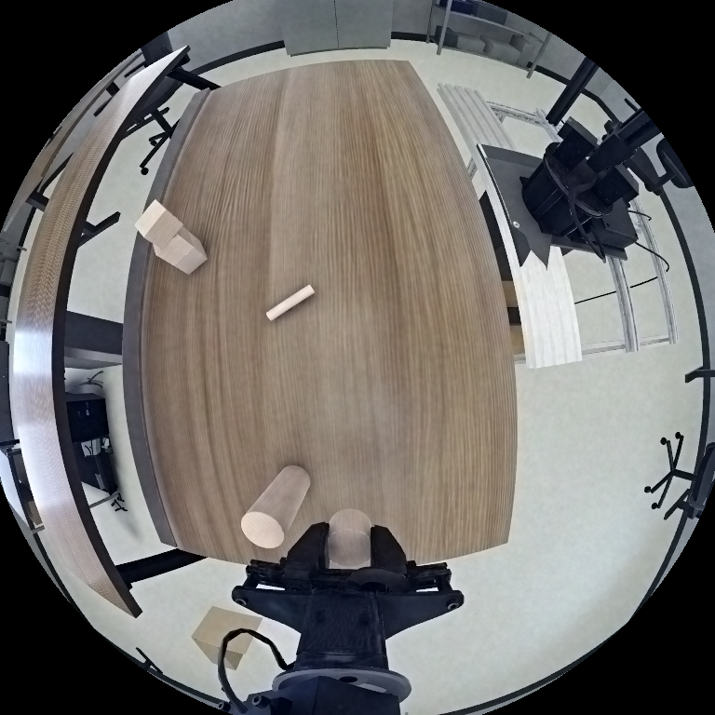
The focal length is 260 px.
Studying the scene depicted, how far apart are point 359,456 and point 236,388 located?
0.132m

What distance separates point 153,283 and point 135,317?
0.047 m

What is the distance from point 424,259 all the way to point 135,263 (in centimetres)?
35.0

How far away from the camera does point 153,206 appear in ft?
0.490

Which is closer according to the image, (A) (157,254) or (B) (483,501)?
(A) (157,254)

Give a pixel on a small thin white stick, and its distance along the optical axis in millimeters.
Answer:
[305, 290], 223 millimeters

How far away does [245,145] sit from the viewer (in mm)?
248

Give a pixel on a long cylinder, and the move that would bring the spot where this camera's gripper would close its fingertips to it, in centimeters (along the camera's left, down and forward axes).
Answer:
(265, 519), offset (5.1, -1.6, -0.5)

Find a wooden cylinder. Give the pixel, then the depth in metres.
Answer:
(357,527), 0.130 metres

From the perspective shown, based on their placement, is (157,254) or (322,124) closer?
(157,254)

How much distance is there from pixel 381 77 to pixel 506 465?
594 millimetres

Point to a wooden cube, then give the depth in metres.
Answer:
[192,260], 0.221 metres

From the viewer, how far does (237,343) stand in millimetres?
231

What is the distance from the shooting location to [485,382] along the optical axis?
0.224m

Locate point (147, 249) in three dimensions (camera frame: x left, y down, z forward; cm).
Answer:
(26.6, -13.8, 23.5)

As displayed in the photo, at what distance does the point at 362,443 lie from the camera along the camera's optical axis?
8.77 inches

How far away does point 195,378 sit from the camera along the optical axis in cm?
23.0

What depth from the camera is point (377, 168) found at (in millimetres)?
240

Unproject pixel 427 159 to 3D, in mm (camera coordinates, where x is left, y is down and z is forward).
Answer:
(-84, -235, 240)

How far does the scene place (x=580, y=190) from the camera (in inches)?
5.90

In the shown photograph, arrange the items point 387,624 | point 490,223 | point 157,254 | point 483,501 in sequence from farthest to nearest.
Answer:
point 490,223 > point 483,501 > point 157,254 > point 387,624
